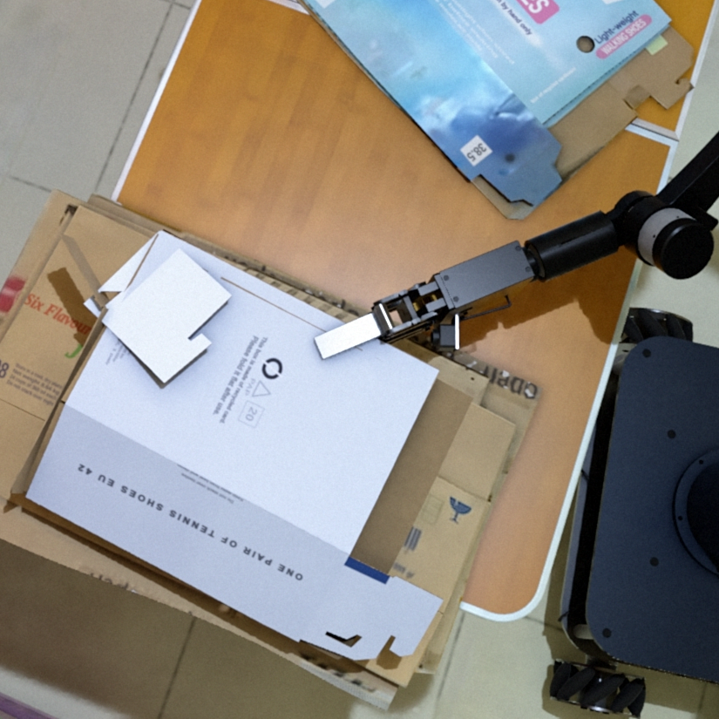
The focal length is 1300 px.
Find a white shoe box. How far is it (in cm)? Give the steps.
Location: (275, 460)
Edges: (171, 574), (308, 304)
Size in pixels = √((308 - 171)² + (574 - 304)²) = 303 px
True size ≈ 29.9 cm
Depth = focal length × true size / size in pixels = 1300 × 29.9 / 303 = 128.3 cm
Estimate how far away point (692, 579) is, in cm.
185.9
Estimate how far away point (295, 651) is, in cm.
133.5
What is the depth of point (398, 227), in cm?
149.7
